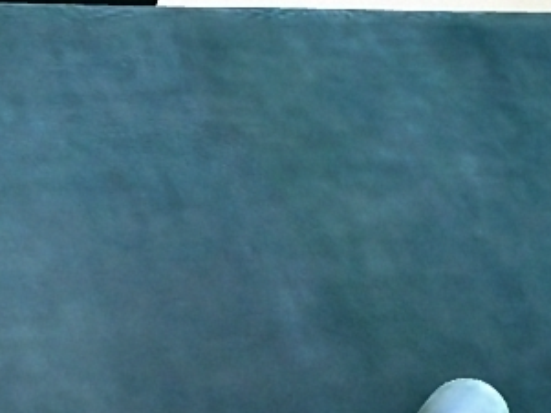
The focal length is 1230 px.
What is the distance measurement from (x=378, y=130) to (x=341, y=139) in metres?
0.02

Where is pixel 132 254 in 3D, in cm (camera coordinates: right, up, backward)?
(-5.3, -1.8, -45.9)

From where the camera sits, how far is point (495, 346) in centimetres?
48.8

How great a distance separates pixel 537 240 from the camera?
530 millimetres

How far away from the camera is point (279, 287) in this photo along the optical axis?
1.548 feet

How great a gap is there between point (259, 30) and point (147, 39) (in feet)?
0.18

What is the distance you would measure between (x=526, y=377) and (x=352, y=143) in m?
0.12

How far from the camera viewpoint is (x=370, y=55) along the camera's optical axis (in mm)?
568

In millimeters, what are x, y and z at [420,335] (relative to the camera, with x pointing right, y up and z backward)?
(56, -50, -479)

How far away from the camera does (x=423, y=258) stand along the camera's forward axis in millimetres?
504

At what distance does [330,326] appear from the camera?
0.47 metres

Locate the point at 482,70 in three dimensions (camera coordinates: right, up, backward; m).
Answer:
(0.096, 0.063, -0.586)

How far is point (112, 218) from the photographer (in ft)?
1.53

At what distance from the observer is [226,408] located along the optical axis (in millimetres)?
432

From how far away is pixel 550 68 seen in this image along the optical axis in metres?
0.60

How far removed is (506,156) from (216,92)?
13.3cm
